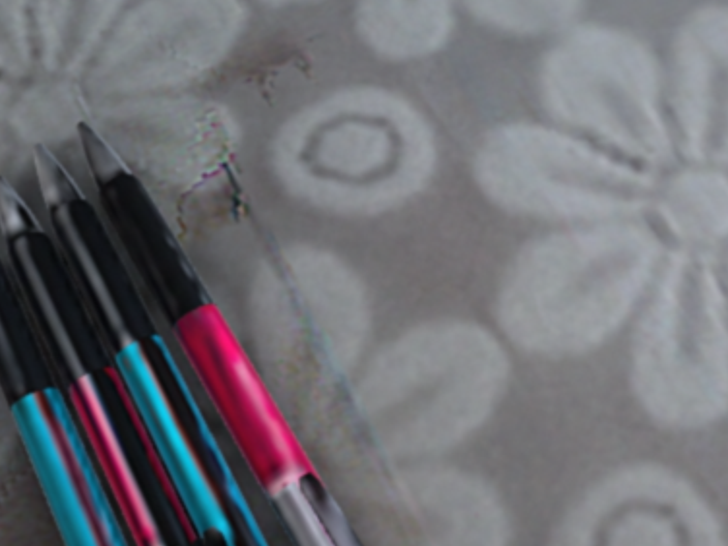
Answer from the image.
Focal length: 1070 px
Seen from the camera, the surface at (239, 177) lies at a depth of 0.228 meters.
The distance separating the surface at (76, 171) and the surface at (239, 177) is roughly 0.036 meters.
The distance from the camera to the surface at (273, 421) is 0.204 meters.
The photo places the surface at (219, 283) at a depth of 0.222 meters.
The camera is separated from the surface at (548, 343) by 0.216 meters.
From the viewpoint of this photo, the surface at (353, 475) is 0.210 meters away.
The z-distance from the camera to the surface at (392, 231) is 0.223 meters.
Relative to the camera, the surface at (76, 171) sits at a depth of 0.230 meters.
